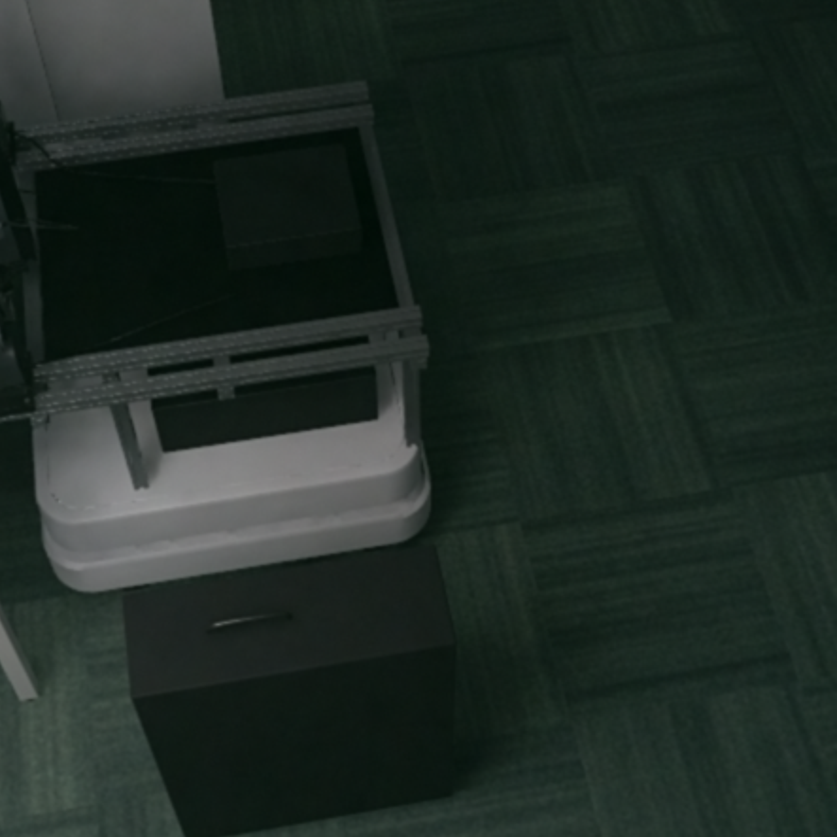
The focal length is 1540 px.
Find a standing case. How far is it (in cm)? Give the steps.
Position in the image: (342, 734)
Endpoints: (139, 721), (455, 670)
Span in the image = √((455 − 139)² + (721 − 670)²) = 320 px
Real span ≈ 54.5 cm
Distance from the camera = focal length × real span ÷ span in the image = 1540 × 54.5 ÷ 320 = 262.3 cm
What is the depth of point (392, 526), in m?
3.35
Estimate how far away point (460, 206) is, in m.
4.08
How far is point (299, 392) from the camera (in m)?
3.14
